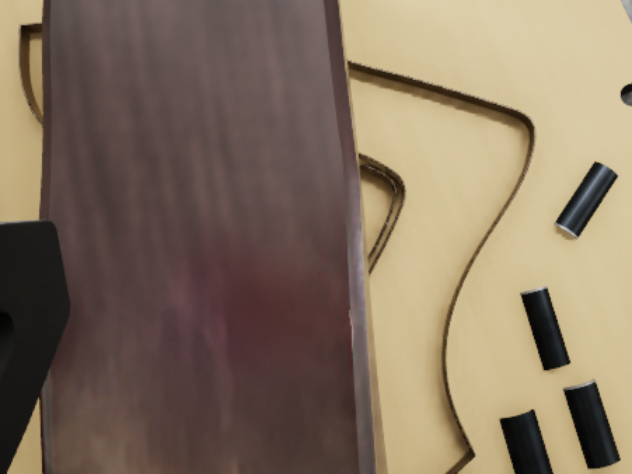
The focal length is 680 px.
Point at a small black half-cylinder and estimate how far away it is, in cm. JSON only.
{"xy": [550, 348], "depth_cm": 20.4}
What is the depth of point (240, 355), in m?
0.132
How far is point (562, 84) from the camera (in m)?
0.218
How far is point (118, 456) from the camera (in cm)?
13.2
